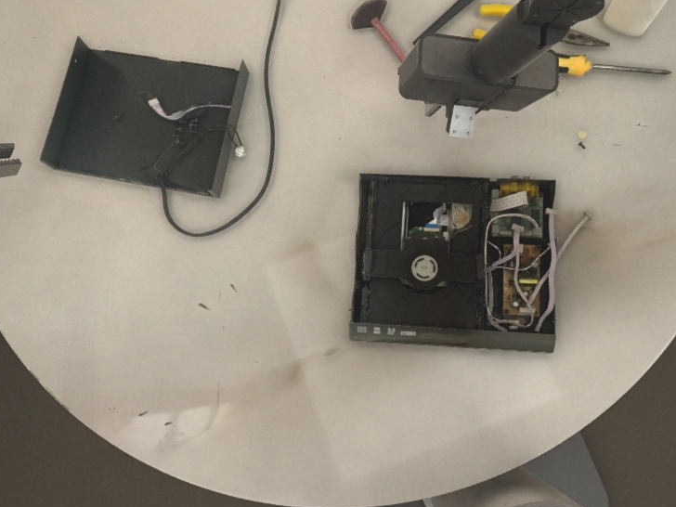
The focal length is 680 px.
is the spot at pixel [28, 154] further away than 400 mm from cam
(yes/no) yes
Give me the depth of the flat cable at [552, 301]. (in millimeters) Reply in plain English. The photo places the flat cable at [552, 301] at a depth of 768 mm.
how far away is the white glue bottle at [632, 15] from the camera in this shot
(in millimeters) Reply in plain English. The estimated depth of the white glue bottle at [632, 15] from the camera is 807 mm.
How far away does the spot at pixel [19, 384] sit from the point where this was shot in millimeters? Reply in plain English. The range from the camera to the spot at pixel [19, 384] is 1605 mm.
